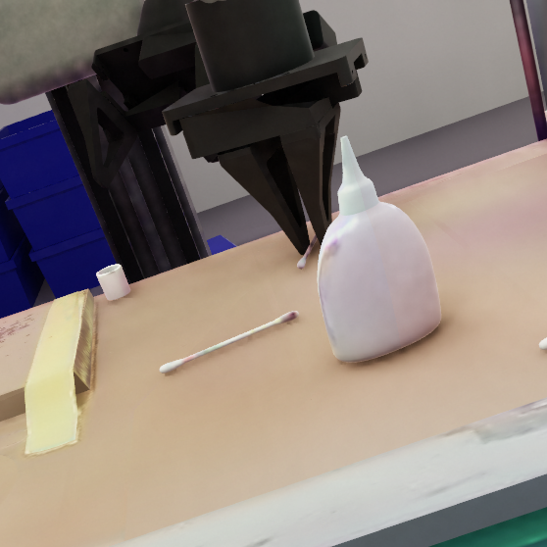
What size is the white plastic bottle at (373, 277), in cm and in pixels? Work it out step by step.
Real size ≈ 5.8 cm
Edges: (356, 213), (394, 351)
Size in the image = √((394 − 356)² + (351 − 213)²) = 143 px
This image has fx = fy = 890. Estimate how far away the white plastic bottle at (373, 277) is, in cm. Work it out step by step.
Distance from the camera = focal length × real size / size in the image = 890 × 5.8 / 143 = 36.1 cm
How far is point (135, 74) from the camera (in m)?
0.691
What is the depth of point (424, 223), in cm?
49.3
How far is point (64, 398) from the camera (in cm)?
41.5
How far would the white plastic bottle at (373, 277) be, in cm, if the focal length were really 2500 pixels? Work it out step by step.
Distance from the camera = focal length × real size / size in the image = 2500 × 5.8 / 143 = 101.4 cm
